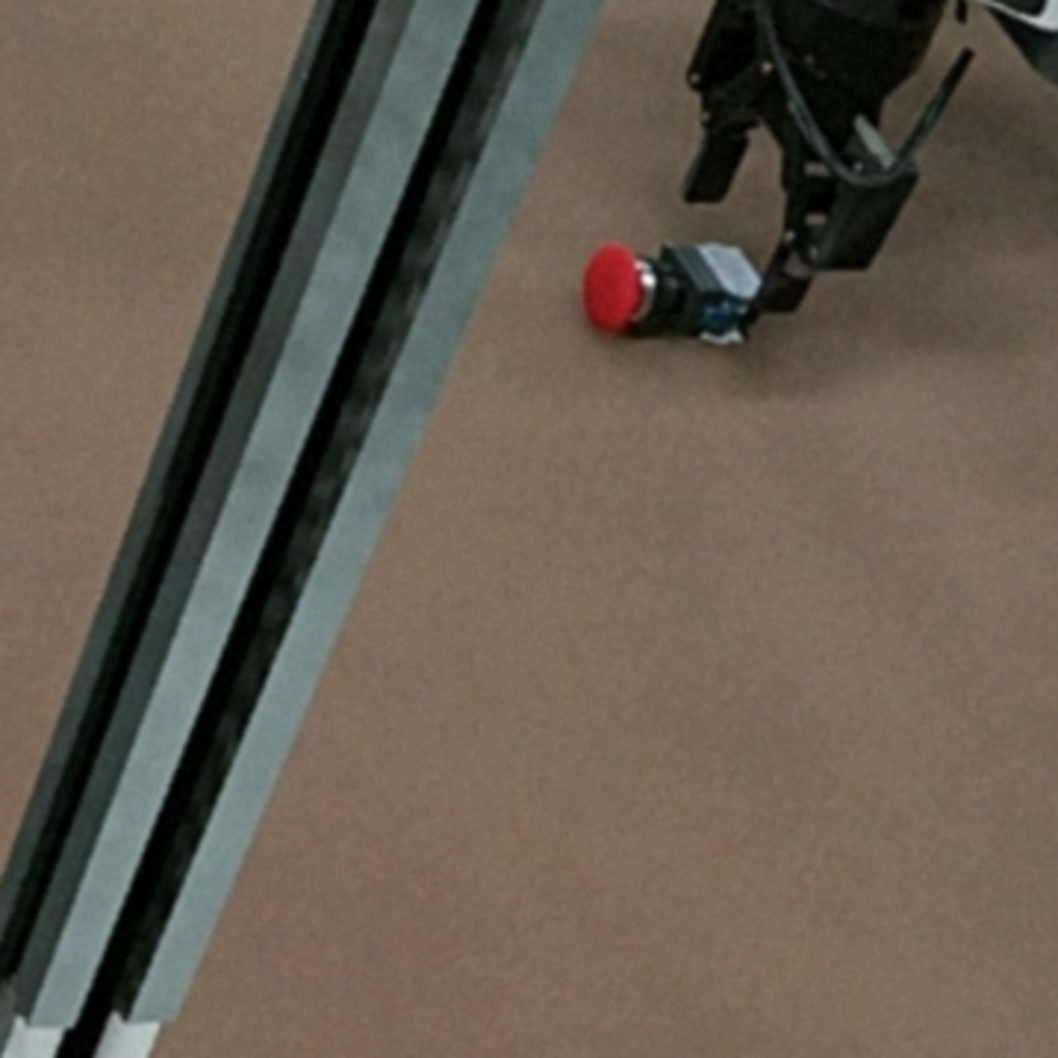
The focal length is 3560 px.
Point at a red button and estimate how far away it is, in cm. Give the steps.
Location: (629, 293)
Endpoints: (671, 329), (676, 245)
Apparent size = √((676 - 671)² + (329 - 245)²) = 84 px
Actual size ≈ 3.8 cm
Distance = focal length × actual size / apparent size = 3560 × 3.8 / 84 = 161.0 cm
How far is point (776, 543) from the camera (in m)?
1.51
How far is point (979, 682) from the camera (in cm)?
148.2
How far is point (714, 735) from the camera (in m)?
1.41
